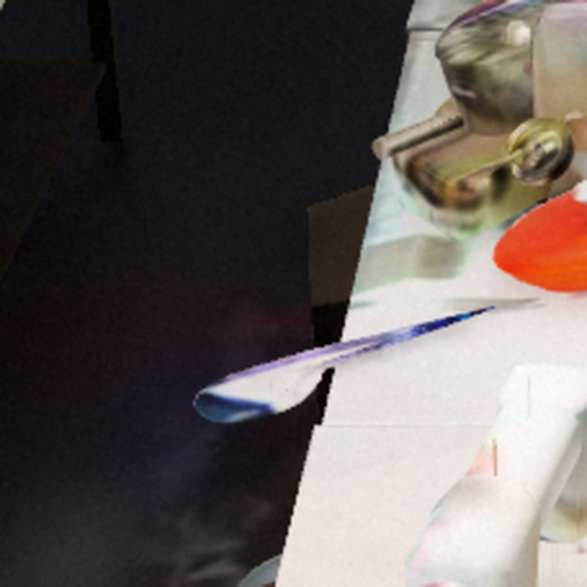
How far off is the spot at pixel (372,490) from whoever took this picture?
(A) 3.1 metres
(B) 5.0 metres
(A) 3.1 metres
Is the camera closer to the spot at pixel (372,423) than to the spot at pixel (413,227)?
(A) No
(B) Yes
(B) Yes
From where the camera is, is the spot at pixel (384,516) the more distant one compared to the spot at pixel (52,585)?
(A) No
(B) Yes
(A) No
Find the distance between the spot at pixel (372,490) and the spot at pixel (402,166).
(A) 1.4 metres
(B) 0.4 metres
(C) 0.8 metres
(C) 0.8 metres
